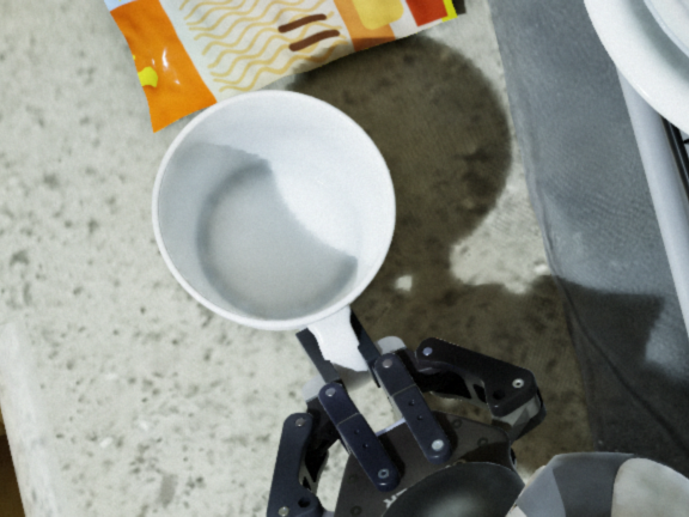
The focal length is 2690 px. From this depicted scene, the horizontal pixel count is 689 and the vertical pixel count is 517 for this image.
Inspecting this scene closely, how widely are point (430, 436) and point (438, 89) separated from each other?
22.0 centimetres

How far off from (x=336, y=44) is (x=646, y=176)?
0.534 ft

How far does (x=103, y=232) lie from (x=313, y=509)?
0.699 feet

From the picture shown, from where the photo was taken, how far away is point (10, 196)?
129.1 cm

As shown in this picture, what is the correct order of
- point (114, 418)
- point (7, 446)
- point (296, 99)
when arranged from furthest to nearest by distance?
point (7, 446) → point (114, 418) → point (296, 99)

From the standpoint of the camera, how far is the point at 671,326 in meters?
1.27

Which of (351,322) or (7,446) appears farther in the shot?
(7,446)

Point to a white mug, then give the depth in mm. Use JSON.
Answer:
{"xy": [257, 216], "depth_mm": 1286}

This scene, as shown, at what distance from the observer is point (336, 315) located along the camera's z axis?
119.8 centimetres

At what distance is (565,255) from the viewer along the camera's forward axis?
1283 millimetres

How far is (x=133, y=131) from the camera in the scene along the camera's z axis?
1.30 m

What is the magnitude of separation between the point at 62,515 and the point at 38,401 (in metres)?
0.06

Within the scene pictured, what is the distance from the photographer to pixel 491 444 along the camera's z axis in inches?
45.08

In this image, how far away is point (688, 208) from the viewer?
1.25 m

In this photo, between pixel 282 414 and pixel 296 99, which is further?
pixel 282 414

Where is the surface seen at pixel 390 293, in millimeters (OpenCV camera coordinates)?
(22, 17, 1289)

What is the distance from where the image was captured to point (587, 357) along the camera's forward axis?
128.2 centimetres

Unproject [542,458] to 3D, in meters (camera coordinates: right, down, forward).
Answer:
(0.094, 0.095, 1.281)
